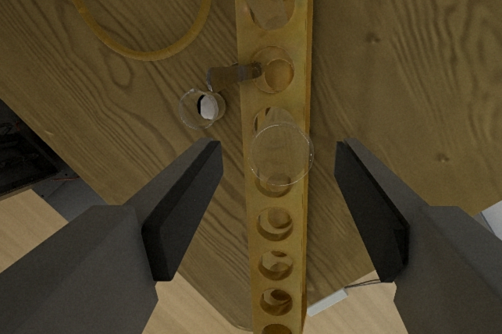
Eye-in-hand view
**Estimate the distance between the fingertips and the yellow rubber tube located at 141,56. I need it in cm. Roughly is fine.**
26

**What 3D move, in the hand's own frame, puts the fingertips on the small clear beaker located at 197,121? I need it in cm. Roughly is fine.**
9 to the left, 3 down, 18 forward

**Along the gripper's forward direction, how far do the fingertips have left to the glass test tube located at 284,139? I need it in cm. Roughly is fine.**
6

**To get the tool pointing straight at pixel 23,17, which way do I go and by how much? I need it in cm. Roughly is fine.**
28 to the left, 7 up

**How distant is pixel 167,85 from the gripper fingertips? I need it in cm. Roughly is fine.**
25

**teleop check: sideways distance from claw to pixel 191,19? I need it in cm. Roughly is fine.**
10 to the left

